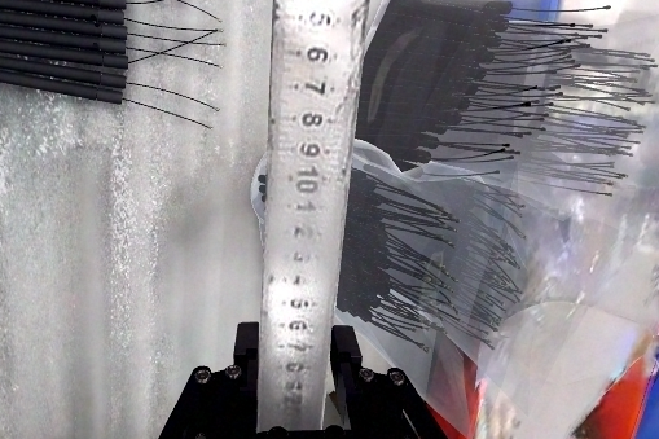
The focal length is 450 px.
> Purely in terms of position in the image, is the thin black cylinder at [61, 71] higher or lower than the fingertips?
higher
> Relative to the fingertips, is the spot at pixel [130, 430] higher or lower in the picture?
lower
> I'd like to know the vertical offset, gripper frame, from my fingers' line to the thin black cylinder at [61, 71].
up 8.3cm
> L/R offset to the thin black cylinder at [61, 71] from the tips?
left 15.0cm
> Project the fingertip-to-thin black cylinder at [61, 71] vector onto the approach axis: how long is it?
around 17.8cm
